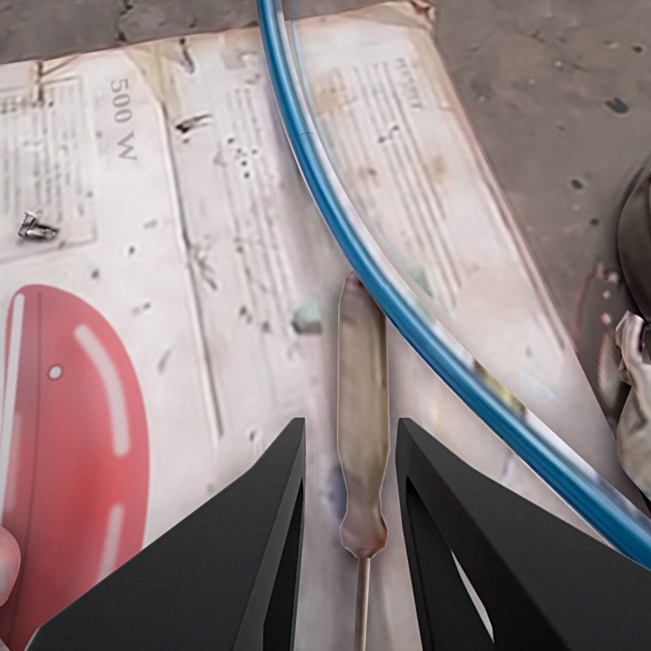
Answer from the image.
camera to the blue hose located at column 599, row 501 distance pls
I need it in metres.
0.102 metres

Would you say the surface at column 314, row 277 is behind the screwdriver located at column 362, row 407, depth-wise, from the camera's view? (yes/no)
yes

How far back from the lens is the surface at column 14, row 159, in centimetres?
17.3 centimetres

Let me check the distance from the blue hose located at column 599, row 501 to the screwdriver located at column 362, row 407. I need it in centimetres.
5.9 centimetres

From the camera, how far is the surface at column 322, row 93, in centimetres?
18.2 centimetres

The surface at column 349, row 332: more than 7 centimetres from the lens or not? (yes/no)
yes

